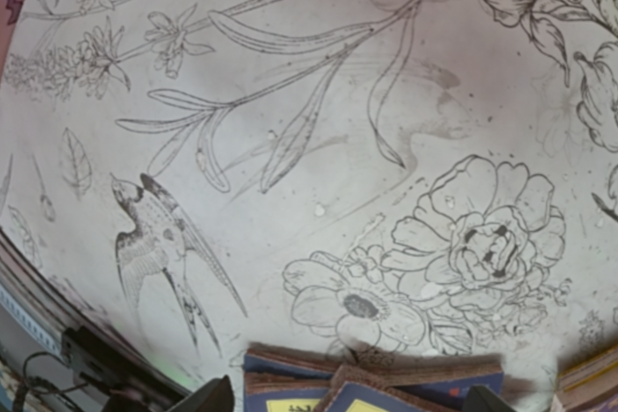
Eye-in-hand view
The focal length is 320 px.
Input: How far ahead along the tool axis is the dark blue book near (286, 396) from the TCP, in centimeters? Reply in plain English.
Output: The along-axis distance from the fingertips to the dark blue book near (286, 396) works out to 7.1 cm.
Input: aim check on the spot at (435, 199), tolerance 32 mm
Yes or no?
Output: No
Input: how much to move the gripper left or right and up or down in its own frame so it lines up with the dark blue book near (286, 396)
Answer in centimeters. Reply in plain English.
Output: The in-plane displacement from the gripper axis to the dark blue book near (286, 396) amounts to 4.2 cm to the left and 9.2 cm down.
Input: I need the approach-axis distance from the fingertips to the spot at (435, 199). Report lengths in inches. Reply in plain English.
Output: The forward offset of the spot at (435, 199) from the gripper's fingertips along the approach axis is 3.4 in.
